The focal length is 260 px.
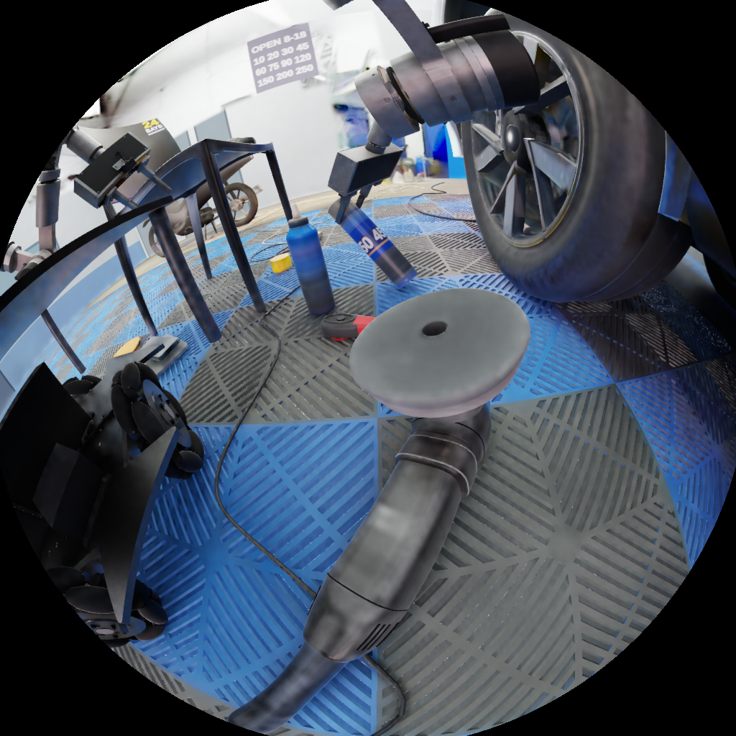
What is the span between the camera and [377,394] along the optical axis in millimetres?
176

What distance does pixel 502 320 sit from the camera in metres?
0.180

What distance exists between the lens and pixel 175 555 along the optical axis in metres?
0.213

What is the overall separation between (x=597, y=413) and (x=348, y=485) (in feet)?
1.177

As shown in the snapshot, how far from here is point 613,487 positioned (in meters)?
0.194

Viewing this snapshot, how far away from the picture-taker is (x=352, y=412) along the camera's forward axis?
35.4cm

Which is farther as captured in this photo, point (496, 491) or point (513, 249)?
point (513, 249)

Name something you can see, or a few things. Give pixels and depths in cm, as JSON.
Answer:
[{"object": "dark grey rotary polisher", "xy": [433, 377], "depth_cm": 16.5}, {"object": "dark grey cord", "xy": [365, 656], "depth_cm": 13.3}, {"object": "blue bottle", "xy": [307, 248], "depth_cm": 44.7}]

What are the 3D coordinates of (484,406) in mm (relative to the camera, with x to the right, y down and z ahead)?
(115, 38, 242)

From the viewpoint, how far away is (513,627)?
0.426 ft

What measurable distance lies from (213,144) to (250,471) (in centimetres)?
64.0

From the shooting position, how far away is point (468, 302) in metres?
0.218

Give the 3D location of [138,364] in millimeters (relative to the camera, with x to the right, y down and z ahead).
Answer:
(-312, -5, 261)

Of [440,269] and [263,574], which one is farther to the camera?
[440,269]

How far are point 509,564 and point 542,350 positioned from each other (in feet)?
1.122

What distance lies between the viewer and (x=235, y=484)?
0.292m

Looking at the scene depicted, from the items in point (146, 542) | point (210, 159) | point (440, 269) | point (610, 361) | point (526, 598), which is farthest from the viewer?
point (440, 269)

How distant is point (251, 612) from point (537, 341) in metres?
0.570
